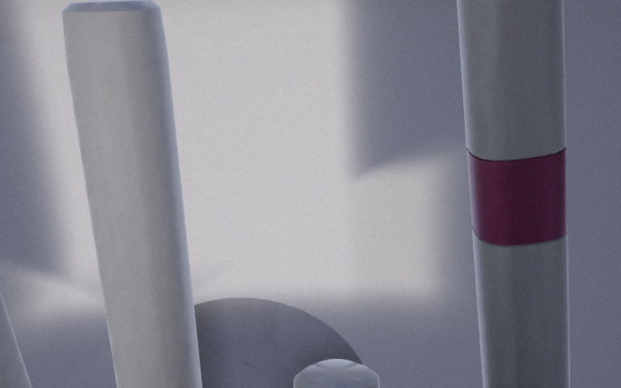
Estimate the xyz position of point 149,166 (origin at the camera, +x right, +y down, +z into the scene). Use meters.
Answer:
(-0.022, -0.004, 0.083)

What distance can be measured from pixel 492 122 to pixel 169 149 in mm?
44

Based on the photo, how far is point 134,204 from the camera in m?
0.08

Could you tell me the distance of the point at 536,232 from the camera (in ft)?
0.28

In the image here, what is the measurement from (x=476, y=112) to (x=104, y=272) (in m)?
0.06

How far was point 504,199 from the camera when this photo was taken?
0.272 feet

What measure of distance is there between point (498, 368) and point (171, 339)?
0.05 m

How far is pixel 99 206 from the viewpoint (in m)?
0.09

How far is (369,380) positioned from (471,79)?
46 millimetres

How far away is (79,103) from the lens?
0.264 feet

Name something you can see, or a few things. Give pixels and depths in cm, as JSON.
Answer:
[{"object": "white marker", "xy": [147, 352], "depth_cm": 9.2}]

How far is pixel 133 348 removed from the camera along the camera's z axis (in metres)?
0.09

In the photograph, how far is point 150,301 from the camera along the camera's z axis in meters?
0.09

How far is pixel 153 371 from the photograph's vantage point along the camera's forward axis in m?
0.09

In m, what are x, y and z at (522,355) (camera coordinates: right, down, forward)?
(0.031, 0.023, 0.090)
